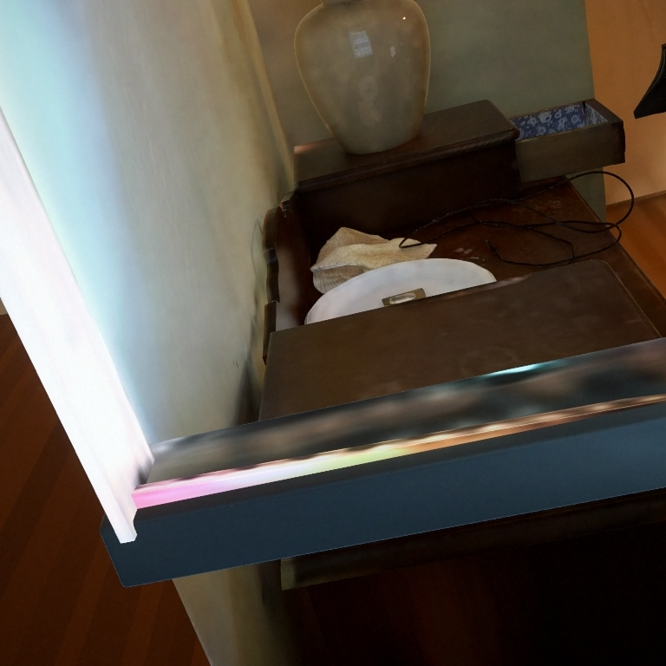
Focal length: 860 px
I'd like the distance from the camera to the dark brown wooden furniture at [421, 175]. Answer in a sentence.
Answer: The camera sees the dark brown wooden furniture at [421, 175] at a depth of 1.43 metres.
Measure how far the cream table lamp at [359, 80] and the black cable at [492, 247] are from each other. Reply in plain English.
Answer: Straight-line distance, the cream table lamp at [359, 80] to the black cable at [492, 247]: 0.35 metres.
What is the distance between the camera and the black cable at [492, 247]? Answer in a sentence.
Answer: From the viewpoint of this photo, the black cable at [492, 247] is 1.28 metres away.
Need the closer of the cream table lamp at [359, 80] and pixel [589, 587] to the camera. Answer in a sentence.
Answer: Of the cream table lamp at [359, 80] and pixel [589, 587], the one in front from the camera's view is pixel [589, 587].
How far is pixel [424, 177] from where the picture was taken? Answer in a sentence.
Answer: The distance between the camera and pixel [424, 177] comes out to 1.43 metres.
Depth reading at pixel [450, 155]? Answer in a sentence.
Answer: The picture puts pixel [450, 155] at a depth of 1.41 metres.
Pixel [587, 532] and pixel [355, 10]: which is further from the camera? Answer in a sentence.
Answer: Given pixel [587, 532] and pixel [355, 10], the farther one from the lens is pixel [355, 10].
